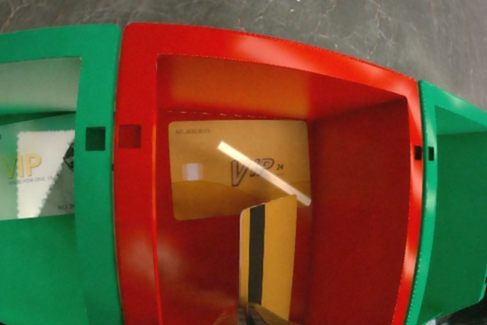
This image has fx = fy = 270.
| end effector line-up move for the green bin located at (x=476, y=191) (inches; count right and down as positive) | +7.2, -0.5 |
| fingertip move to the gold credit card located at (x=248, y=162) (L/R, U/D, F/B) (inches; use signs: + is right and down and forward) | +0.3, -1.0, +3.1 |
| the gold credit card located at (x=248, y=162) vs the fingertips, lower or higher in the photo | higher |
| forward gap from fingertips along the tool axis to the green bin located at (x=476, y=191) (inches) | 2.4 |
